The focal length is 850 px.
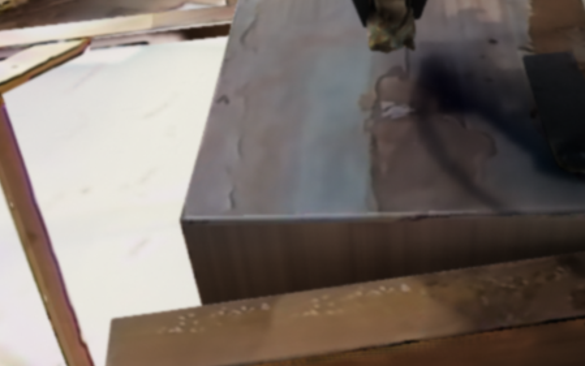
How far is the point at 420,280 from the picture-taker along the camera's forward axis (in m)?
0.307

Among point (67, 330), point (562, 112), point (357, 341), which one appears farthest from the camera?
point (67, 330)

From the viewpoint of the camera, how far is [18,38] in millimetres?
726

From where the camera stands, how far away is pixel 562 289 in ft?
0.976

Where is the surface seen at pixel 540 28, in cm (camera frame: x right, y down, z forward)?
(11.8, -7.4, 40.5)

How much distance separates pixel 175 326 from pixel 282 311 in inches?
1.51

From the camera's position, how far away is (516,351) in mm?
295

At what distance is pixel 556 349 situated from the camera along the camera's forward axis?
29.7cm

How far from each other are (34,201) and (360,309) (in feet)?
2.021

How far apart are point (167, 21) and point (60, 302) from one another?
1.224ft

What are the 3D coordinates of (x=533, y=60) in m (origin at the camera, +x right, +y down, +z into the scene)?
(0.108, -0.055, 0.380)

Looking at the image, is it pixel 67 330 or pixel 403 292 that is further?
pixel 67 330

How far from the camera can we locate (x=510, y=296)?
297 mm

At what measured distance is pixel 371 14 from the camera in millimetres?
352

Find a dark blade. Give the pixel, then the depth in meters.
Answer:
(567, 140), 0.334 meters

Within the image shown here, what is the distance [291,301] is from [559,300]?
0.094 m

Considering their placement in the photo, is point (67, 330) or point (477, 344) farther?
point (67, 330)

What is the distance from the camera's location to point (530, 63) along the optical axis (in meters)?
0.379
